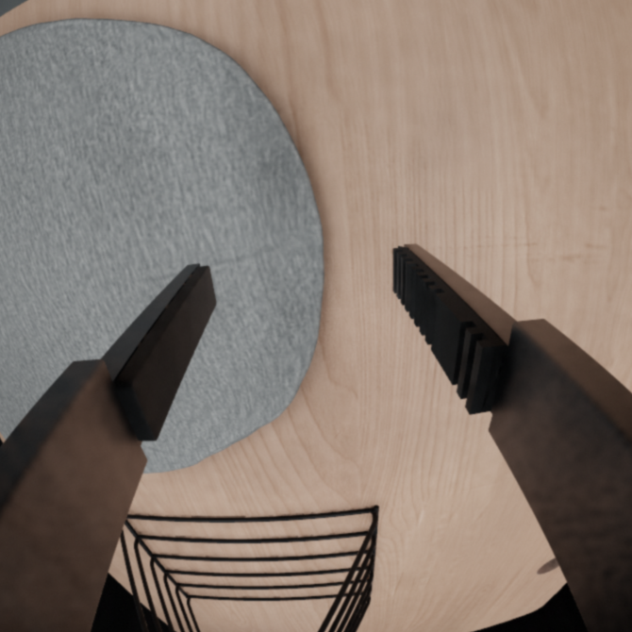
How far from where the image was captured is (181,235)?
0.138 m

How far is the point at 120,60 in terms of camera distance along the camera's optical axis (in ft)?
0.343

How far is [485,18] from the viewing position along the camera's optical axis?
10.7cm

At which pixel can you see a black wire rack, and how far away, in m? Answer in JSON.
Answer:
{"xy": [360, 610], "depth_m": 0.245}

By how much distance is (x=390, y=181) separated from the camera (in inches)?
5.44

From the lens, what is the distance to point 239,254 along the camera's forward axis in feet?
0.470

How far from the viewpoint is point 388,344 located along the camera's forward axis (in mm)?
169

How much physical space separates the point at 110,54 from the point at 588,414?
0.561ft

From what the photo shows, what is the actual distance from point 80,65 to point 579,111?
0.713 ft

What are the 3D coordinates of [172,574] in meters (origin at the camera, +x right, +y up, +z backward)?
(-0.134, -0.242, -0.267)

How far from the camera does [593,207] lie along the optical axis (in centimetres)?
14.3

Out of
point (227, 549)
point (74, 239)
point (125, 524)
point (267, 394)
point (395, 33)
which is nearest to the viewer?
point (395, 33)

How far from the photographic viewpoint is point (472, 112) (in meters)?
0.126

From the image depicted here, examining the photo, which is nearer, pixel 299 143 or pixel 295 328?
pixel 299 143

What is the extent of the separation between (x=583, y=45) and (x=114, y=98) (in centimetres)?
20.9

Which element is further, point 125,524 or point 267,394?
point 125,524

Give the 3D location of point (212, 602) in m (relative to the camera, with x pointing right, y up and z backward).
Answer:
(-0.108, -0.303, -0.297)

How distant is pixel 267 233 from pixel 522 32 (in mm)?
145
